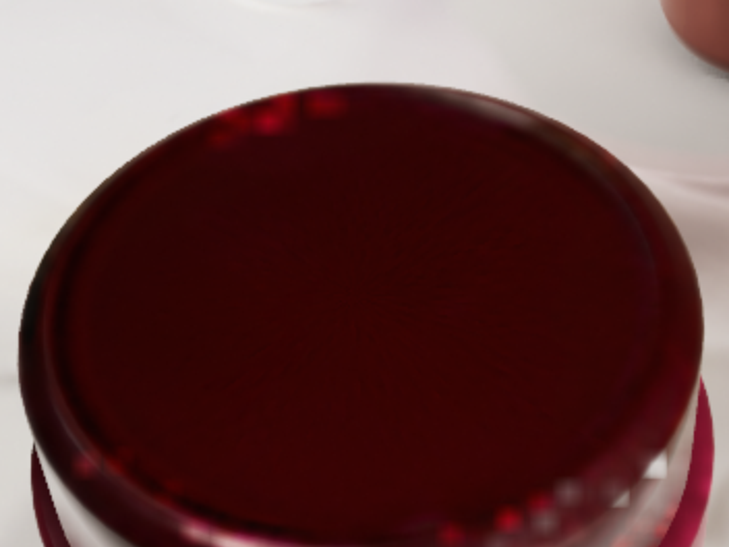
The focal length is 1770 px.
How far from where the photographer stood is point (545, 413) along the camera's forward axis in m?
0.139

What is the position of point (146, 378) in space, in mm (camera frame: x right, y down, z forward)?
(-18, 9, 144)

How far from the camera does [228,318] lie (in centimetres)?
14.8

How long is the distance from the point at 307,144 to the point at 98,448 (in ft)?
0.127

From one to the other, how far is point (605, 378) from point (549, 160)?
0.026 m

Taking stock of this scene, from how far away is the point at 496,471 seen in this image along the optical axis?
0.136m

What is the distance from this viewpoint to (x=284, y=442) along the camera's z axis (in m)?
0.139

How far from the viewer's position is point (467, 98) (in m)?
0.164

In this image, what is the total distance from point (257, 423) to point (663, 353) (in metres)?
0.033

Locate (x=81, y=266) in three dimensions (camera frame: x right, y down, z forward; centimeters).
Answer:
(-2.5, -0.1, 15.3)

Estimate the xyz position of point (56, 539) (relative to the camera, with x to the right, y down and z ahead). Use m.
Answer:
(-0.027, 0.023, 0.154)

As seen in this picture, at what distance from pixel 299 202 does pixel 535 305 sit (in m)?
0.024

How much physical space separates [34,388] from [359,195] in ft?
0.111

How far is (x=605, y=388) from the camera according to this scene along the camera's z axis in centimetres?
14.1

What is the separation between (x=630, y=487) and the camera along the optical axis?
13.6 cm

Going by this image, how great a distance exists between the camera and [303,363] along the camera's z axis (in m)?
0.144

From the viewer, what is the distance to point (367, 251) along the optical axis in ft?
0.501
